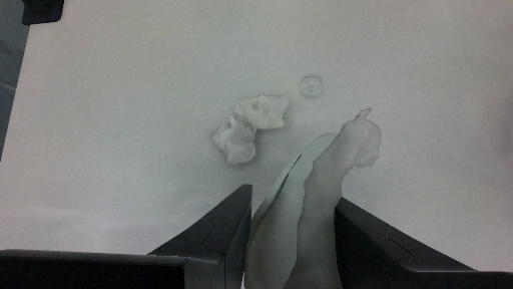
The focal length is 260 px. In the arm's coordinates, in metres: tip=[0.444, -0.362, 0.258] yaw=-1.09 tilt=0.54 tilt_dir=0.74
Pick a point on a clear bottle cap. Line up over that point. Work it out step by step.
Clear bottle cap: pixel (311, 83)
Spot straight below the gripper: (289, 197)
Gap right in the image ≈ 0.025 m
Gap up in the image ≈ 0.147 m
Image right, in the arm's axes = (cos(yaw), sin(yaw)) = (cos(-1.09), sin(-1.09)) = (0.462, -0.887)
Image up, in the arm's axes = (-sin(yaw), cos(yaw)) = (0.887, 0.462)
Move = gap right × image right + gap up × image up = 0.025 × (0.462, -0.887) + 0.147 × (0.887, 0.462) = (0.142, 0.046) m
New position = tip + move = (0.444, -0.362) + (0.142, 0.046) = (0.586, -0.316) m
Length of the move = √(0.142² + 0.046²) = 0.149 m
Lined up before the move (within 0.02 m)? 0.149 ≥ 0.02, so no
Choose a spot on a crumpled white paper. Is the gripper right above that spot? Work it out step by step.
Crumpled white paper: pixel (239, 138)
Spot straight below the gripper: (289, 197)
Gap right in the image ≈ -0.063 m
Gap up in the image ≈ 0.069 m
Image right, in the arm's axes = (cos(yaw), sin(yaw)) = (cos(-1.09), sin(-1.09)) = (0.462, -0.887)
Image up, in the arm's axes = (-sin(yaw), cos(yaw)) = (0.887, 0.462)
Move = gap right × image right + gap up × image up = -0.063 × (0.462, -0.887) + 0.069 × (0.887, 0.462) = (0.032, 0.088) m
New position = tip + move = (0.444, -0.362) + (0.032, 0.088) = (0.476, -0.274) m
Length of the move = √(0.032² + 0.088²) = 0.094 m
Lined up (within 0.02 m)? 0.094 ≥ 0.02, so no
